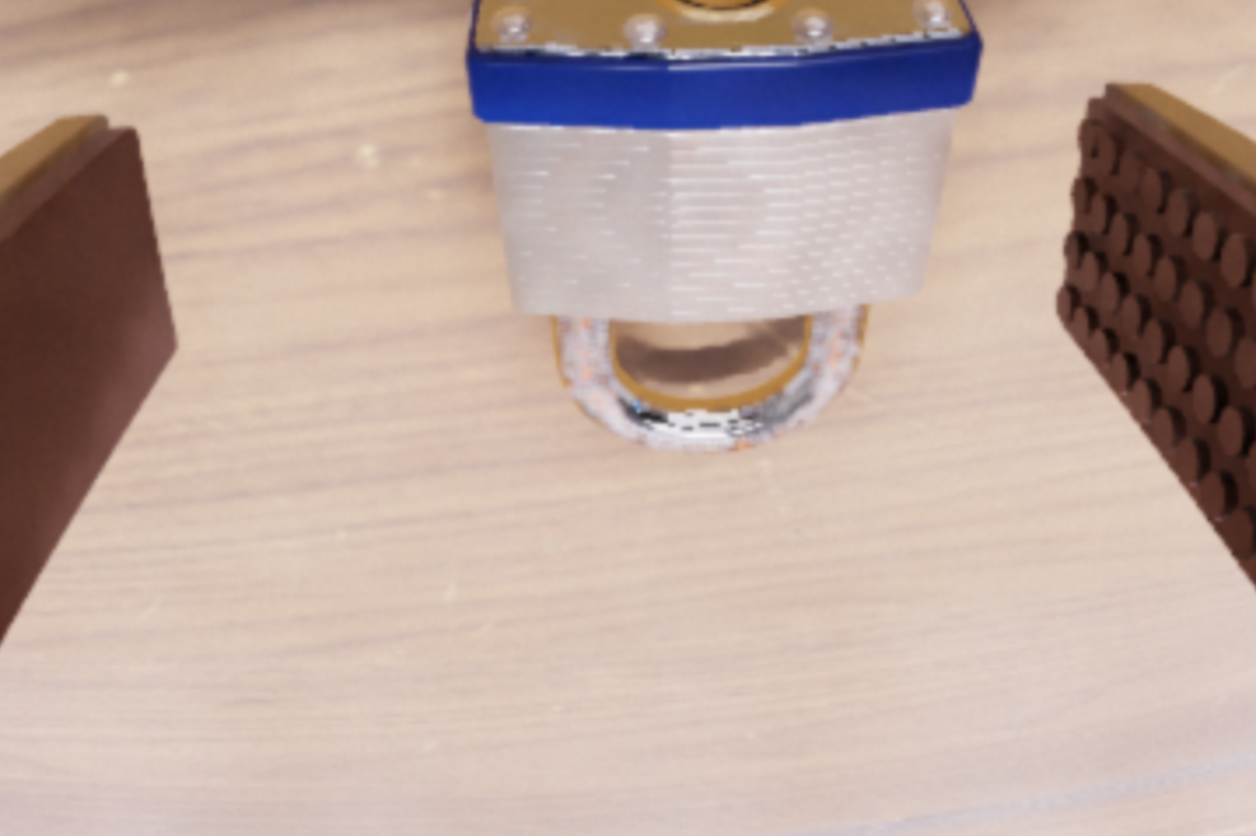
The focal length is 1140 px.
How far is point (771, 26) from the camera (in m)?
0.11
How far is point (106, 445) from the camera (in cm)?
7.7
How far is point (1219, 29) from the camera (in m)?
0.13
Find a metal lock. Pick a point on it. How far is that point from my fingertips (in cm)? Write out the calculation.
Where the fingertips would meet: at (608, 169), depth: about 10.0 cm
Metal lock: at (697, 148), depth: about 11.1 cm
Forward = object depth - fingertip depth = 11.1 - 10.0 = 1.1 cm
Right of the fingertips: about 0.9 cm
Down from the fingertips: about -0.4 cm
Distance = sqrt(forward^2 + right^2 + down^2) = sqrt(1.1^2 + 0.9^2 + (-0.4)^2) = 1.5 cm
